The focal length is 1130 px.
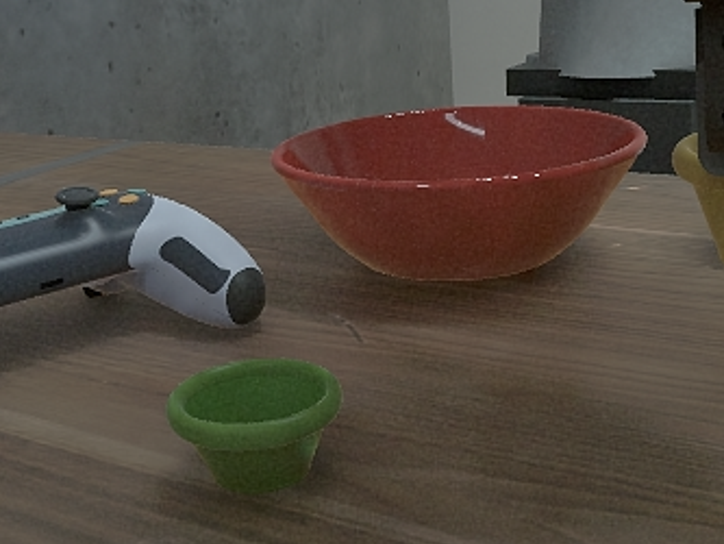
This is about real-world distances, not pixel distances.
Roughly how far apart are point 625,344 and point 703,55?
0.561 feet

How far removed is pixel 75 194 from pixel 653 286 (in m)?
0.235

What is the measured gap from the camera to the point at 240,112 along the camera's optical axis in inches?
51.41

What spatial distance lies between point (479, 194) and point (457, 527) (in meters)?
0.164

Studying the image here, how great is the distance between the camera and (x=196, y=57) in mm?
1235

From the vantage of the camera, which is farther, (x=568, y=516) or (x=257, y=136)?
(x=257, y=136)

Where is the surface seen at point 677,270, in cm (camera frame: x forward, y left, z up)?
(48.0, -13.2, 0.0)

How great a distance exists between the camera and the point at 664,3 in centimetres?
86.5

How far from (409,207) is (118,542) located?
0.187m

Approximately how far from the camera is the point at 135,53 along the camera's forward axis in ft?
3.798

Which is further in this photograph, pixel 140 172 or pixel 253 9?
pixel 253 9

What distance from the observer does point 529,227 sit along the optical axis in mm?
448

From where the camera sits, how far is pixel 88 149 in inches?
33.24

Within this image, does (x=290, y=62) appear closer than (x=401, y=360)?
No

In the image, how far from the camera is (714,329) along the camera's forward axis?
16.31 inches

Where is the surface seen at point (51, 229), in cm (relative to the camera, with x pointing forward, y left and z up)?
(43.6, 12.1, 1.7)

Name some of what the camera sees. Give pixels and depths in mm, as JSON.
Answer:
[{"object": "red bowl", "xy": [498, 183], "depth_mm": 425}, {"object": "green stacking cup", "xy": [281, 431], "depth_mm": 302}]

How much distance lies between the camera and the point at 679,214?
56.1cm
